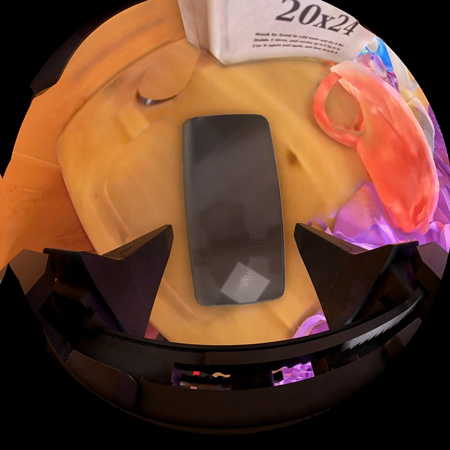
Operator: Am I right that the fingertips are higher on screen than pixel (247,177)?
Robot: no
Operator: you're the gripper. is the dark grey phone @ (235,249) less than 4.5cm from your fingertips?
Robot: yes
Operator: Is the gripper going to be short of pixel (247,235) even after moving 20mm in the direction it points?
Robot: no
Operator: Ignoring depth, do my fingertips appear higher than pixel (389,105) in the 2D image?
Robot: no
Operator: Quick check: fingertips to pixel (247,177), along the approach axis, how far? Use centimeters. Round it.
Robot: 3cm
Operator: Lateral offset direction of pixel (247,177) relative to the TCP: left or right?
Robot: right
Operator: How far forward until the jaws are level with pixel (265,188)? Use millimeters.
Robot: 25mm
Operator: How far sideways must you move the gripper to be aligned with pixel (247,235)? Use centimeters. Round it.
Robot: right 1cm
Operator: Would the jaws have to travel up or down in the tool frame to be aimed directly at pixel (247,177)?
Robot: up
